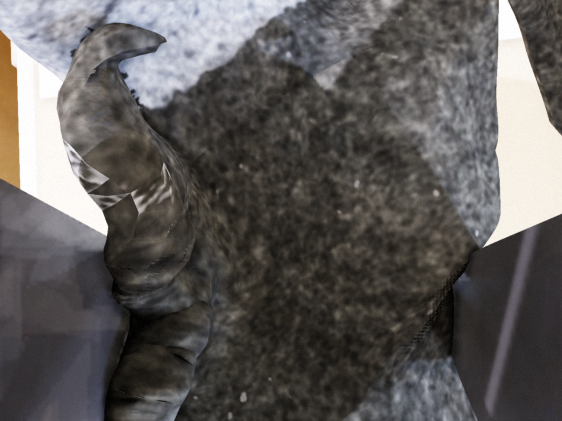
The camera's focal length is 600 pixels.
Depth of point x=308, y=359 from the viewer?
8.2 cm.
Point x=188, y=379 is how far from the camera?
7.2 cm.
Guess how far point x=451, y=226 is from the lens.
8.1 cm.
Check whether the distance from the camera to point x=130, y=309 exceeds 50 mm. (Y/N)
Y.
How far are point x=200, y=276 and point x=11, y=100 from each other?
43.1 cm.
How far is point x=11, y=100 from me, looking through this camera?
45.3 cm.
